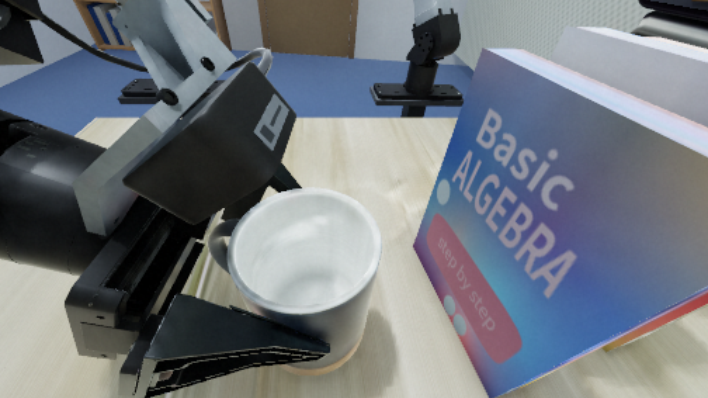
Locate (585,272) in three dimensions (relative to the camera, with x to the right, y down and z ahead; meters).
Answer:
(0.110, 0.035, 0.126)

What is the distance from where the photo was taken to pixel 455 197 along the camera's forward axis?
219mm

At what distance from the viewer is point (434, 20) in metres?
0.495

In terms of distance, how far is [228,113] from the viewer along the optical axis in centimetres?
6.7

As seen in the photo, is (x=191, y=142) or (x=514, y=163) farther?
(x=514, y=163)

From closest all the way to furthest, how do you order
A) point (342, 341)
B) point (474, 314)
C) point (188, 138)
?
1. point (188, 138)
2. point (342, 341)
3. point (474, 314)

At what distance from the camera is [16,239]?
0.324 feet

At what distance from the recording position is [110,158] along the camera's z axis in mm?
69

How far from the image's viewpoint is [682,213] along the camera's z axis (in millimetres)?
92

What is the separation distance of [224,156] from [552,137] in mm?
149

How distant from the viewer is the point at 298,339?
0.125 m

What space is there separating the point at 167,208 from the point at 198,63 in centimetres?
4.5

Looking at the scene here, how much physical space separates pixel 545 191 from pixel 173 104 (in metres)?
0.165

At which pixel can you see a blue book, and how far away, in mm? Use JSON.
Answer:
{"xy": [673, 211], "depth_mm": 94}

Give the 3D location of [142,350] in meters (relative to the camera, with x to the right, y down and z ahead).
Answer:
(-0.075, 0.054, 0.096)

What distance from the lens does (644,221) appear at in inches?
4.03

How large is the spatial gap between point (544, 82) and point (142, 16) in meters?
0.168

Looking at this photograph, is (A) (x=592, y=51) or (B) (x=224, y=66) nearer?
(B) (x=224, y=66)
